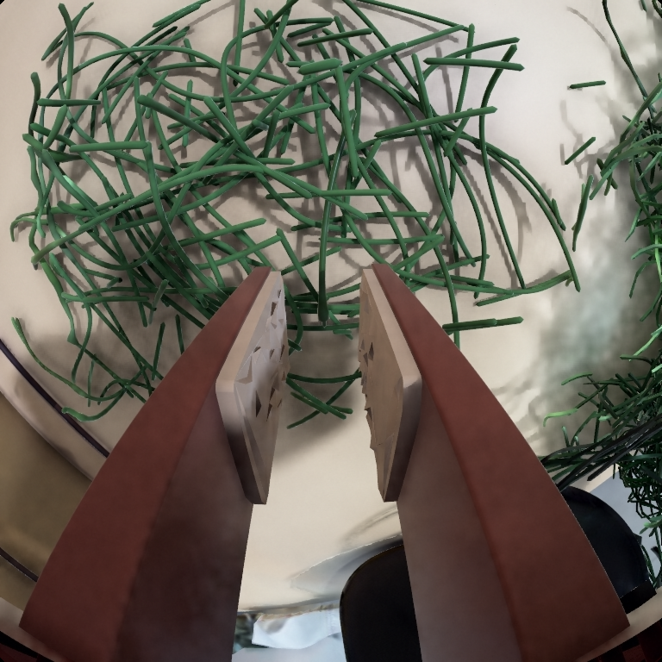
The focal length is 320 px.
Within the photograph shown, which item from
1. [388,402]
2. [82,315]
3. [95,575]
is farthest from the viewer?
[82,315]

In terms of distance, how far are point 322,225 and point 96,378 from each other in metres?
0.13

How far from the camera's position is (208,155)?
68 mm

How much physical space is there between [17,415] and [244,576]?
24.8 cm

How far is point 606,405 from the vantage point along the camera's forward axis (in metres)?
0.10

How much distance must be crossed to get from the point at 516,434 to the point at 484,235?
3.28 inches

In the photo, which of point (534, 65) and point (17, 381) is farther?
point (17, 381)

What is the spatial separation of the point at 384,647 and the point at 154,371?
0.720 ft

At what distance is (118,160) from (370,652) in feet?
0.97

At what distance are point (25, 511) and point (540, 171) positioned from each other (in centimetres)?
30.5

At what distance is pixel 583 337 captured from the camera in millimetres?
122

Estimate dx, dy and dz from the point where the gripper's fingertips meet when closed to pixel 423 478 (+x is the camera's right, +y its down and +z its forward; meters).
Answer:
(0.011, 0.018, -0.041)

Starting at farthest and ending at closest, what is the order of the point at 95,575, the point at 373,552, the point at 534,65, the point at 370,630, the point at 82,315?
the point at 373,552 → the point at 370,630 → the point at 82,315 → the point at 534,65 → the point at 95,575

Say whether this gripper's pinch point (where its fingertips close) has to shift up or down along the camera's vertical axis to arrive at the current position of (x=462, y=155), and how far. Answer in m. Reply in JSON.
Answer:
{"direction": "up", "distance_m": 0.053}

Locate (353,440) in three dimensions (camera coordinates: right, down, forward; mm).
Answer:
(11, 51, 145)

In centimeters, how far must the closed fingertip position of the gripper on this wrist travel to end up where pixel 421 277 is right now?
3.9

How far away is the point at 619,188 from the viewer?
0.09 m

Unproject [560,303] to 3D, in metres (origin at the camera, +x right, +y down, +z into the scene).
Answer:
(0.099, -0.012, 0.113)

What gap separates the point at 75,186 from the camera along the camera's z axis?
66mm

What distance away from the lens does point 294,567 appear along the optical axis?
22.6cm

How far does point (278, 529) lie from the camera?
0.618 feet

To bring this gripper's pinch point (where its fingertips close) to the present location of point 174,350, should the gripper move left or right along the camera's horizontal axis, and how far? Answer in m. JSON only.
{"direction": "left", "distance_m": 0.062}

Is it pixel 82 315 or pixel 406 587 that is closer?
pixel 82 315

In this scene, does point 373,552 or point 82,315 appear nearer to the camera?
point 82,315

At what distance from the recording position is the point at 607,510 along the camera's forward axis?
0.12m

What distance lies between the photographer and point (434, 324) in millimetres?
39

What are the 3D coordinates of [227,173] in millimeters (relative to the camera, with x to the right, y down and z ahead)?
(-33, -50, 90)
